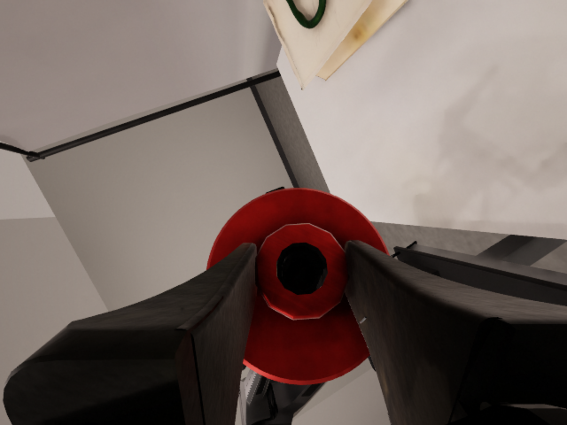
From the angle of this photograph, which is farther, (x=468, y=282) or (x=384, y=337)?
(x=468, y=282)

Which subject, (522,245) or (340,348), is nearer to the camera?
(340,348)

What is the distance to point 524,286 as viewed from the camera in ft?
0.989

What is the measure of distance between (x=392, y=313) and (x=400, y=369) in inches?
0.49

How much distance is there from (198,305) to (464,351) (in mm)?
47

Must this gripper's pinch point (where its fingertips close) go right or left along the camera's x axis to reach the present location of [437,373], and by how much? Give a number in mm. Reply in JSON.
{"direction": "right", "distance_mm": 21}

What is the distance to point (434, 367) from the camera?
0.142ft

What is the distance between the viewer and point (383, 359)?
66 millimetres

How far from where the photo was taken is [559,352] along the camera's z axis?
0.032 metres

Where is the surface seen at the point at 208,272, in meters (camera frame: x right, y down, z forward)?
(-0.022, 0.018, 0.067)

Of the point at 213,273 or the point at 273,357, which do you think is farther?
the point at 273,357

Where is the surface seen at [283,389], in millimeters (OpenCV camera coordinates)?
(1, 359, 462)

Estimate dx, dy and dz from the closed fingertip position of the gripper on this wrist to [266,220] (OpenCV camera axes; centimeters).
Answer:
(-1.6, -1.8, 1.0)

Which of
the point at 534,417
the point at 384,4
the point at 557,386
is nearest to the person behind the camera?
the point at 534,417

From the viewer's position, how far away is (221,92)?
1168mm

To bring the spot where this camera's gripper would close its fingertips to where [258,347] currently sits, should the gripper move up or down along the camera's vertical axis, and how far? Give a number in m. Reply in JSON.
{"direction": "down", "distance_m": 0.034}

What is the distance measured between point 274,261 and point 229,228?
0.033 metres

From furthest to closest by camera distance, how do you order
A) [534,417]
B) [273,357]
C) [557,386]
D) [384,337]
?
[273,357] > [384,337] > [557,386] > [534,417]

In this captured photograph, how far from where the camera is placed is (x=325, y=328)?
0.096 meters

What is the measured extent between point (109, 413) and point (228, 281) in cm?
3.2

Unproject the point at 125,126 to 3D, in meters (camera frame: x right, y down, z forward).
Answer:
(-0.751, -0.410, 1.080)

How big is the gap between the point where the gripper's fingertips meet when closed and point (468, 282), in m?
0.425

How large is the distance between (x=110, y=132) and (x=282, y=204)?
1307mm

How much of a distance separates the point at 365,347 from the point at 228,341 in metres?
0.066

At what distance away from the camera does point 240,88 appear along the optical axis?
119.1 centimetres

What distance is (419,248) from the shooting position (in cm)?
51.4

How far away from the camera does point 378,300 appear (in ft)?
0.227
